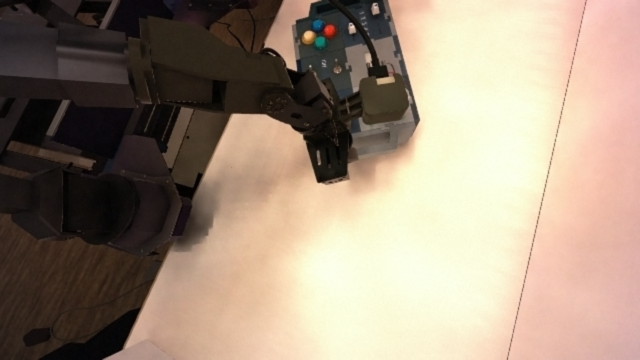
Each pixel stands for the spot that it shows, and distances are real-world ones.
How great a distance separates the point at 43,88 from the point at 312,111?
0.19 metres

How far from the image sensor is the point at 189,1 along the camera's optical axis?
1.933 ft

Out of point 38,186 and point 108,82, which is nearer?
point 108,82

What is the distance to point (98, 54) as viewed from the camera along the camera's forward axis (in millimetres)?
150

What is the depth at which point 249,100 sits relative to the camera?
0.20m

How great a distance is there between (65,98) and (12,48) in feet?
0.10

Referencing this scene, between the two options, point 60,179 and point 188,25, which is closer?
point 188,25

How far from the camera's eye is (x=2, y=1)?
123 millimetres

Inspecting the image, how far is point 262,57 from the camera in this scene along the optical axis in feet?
0.68

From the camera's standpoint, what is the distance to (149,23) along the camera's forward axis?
172 millimetres

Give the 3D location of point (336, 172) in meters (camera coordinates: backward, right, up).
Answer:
(-0.299, 0.022, 0.010)

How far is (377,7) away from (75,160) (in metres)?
1.02

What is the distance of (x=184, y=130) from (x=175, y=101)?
0.60m

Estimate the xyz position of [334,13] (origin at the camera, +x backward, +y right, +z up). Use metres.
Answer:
(-0.521, 0.033, 0.379)

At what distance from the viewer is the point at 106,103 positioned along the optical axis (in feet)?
0.54

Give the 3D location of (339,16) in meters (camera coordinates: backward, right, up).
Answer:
(-0.517, 0.044, 0.369)

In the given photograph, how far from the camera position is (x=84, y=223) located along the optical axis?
34.8 cm

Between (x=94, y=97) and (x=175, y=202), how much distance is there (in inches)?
13.60

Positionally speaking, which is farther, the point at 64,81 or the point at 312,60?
the point at 312,60

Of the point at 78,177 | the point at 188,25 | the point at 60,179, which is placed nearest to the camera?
the point at 188,25

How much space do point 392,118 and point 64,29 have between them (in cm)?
27.9

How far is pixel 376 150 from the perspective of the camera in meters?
0.43

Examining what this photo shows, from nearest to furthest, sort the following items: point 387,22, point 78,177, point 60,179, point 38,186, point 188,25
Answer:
1. point 188,25
2. point 38,186
3. point 60,179
4. point 78,177
5. point 387,22
